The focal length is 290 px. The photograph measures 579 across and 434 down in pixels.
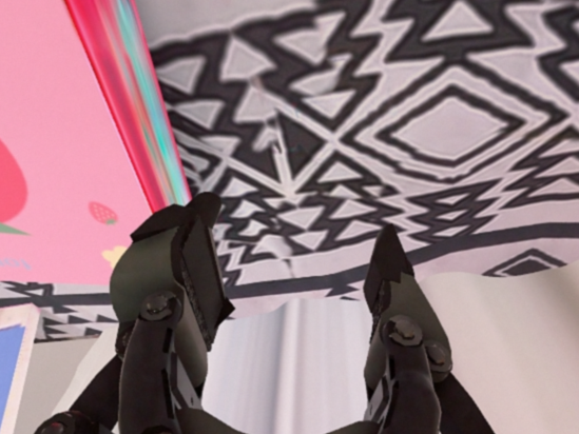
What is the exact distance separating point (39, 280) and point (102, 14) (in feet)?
0.75

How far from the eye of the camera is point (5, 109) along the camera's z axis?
155mm

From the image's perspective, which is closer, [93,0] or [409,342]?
[409,342]

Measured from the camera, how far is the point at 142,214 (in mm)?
199

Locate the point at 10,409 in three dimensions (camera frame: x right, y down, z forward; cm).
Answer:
(-33.7, 23.1, 36.3)

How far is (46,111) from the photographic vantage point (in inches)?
6.09

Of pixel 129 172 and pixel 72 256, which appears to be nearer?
pixel 129 172

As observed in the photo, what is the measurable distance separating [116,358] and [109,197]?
0.450 feet

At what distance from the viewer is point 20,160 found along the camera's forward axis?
0.18m

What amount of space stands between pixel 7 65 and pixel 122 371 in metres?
0.16

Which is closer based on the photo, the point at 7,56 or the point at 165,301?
the point at 165,301

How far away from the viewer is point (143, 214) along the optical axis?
19.9cm

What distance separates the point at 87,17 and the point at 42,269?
0.21 metres

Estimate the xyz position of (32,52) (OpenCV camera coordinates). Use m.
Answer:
(-0.120, -0.077, 0.136)

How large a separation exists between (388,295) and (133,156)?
6.43 inches

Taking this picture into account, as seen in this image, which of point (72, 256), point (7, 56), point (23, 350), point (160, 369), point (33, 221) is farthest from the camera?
point (23, 350)

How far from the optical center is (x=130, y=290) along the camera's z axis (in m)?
0.08

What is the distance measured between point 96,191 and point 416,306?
19.4cm

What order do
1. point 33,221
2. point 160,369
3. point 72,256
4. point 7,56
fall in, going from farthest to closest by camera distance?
point 72,256 > point 33,221 > point 7,56 > point 160,369

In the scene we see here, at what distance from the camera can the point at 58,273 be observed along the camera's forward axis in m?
0.25

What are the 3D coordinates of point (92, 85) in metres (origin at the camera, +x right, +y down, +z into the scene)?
(-0.097, -0.065, 0.144)

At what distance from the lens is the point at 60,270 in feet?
0.81

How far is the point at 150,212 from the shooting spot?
20.0cm
